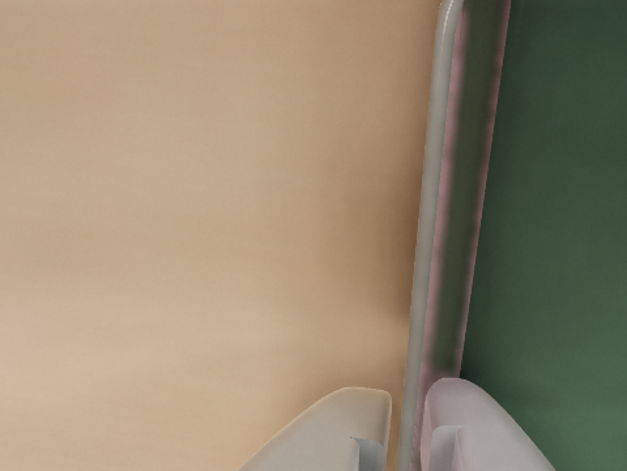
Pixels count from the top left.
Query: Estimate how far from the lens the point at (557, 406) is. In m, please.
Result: Close to 0.096 m.
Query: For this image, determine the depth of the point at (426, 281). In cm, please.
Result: The camera is 6.2 cm from the point at (426, 281).
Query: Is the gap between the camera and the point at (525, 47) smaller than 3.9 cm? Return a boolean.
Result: False
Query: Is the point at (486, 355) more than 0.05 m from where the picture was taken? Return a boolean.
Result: True
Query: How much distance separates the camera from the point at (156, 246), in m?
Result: Somewhere near 0.102 m.
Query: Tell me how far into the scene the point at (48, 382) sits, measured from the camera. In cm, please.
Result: Its depth is about 11.8 cm.
